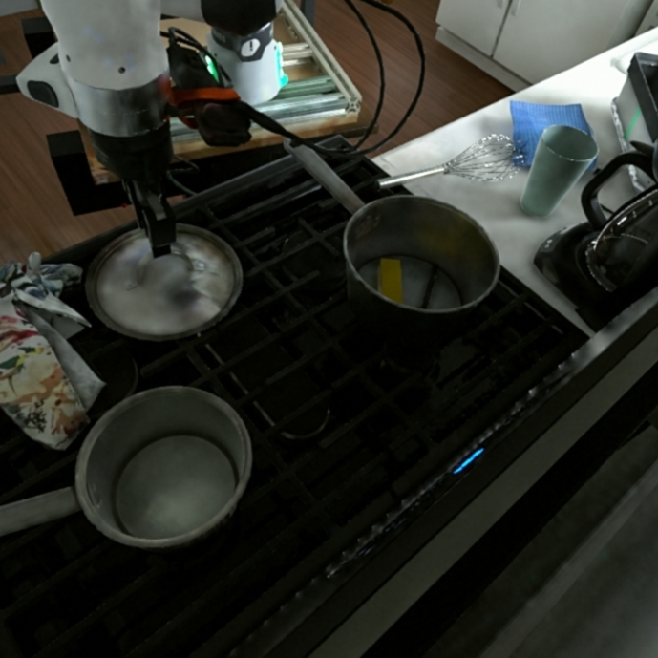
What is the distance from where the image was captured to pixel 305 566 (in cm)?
54.5

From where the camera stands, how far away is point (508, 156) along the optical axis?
102.1 cm

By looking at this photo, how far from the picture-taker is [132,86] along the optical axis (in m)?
0.464

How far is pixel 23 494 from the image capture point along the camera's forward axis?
565mm

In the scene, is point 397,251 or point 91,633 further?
point 397,251

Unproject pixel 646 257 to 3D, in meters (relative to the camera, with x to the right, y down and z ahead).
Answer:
(0.398, -0.090, 0.692)

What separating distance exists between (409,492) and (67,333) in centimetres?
42.9

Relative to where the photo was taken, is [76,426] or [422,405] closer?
[76,426]

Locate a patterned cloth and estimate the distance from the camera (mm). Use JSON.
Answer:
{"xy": [38, 400], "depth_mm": 576}

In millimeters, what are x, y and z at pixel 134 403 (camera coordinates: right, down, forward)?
(-190, 73, 545)

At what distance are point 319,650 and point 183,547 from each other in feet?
0.862

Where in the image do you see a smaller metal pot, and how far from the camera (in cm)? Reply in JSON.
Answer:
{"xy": [164, 479], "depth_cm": 57.6}

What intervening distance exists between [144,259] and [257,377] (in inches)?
7.86

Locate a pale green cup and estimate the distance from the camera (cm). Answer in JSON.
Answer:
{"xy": [565, 148], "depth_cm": 89.3}

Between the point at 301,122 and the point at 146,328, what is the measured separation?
719 mm

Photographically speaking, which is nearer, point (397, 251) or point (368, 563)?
point (368, 563)

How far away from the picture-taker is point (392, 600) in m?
0.312

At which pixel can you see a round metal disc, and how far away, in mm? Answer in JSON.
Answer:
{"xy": [188, 274], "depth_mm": 720}

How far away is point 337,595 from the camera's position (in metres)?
0.304

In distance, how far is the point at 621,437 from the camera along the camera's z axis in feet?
1.296

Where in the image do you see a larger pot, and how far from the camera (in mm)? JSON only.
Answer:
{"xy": [437, 240], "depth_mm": 764}

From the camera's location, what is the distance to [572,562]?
598mm
